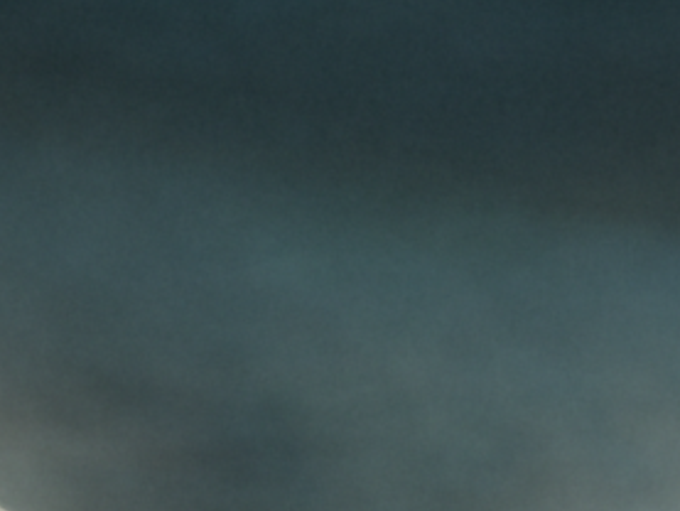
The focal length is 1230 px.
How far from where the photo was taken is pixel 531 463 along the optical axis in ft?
0.254

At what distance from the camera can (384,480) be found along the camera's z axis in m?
0.087

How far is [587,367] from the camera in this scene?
0.061m

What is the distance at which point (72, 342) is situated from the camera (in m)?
0.073

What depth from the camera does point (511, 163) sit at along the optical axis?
4.5 cm

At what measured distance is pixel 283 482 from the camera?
9.3 centimetres

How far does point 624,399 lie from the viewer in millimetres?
64

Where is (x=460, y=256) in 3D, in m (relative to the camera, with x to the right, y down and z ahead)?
(0.005, 0.000, 0.053)

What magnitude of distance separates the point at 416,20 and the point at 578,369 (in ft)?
0.092

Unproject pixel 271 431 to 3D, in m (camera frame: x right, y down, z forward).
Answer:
(-0.004, 0.012, 0.082)

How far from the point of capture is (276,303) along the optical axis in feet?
0.202

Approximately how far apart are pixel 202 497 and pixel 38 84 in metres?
0.061

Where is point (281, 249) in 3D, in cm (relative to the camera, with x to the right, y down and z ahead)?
(-0.3, 0.0, 5.6)

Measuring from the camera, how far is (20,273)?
6.5cm
